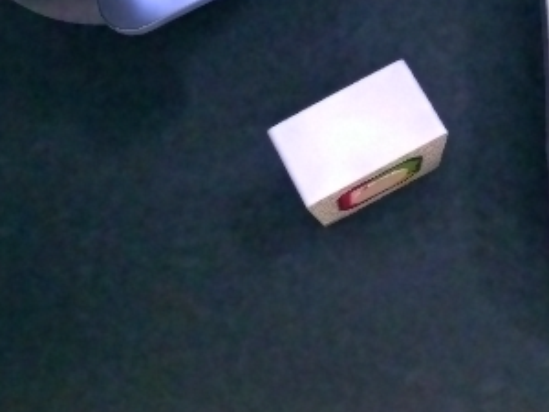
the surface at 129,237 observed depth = 18.3 cm
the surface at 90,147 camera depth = 19.1 cm
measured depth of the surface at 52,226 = 18.9 cm
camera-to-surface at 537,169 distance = 16.0 cm
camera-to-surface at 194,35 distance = 18.9 cm
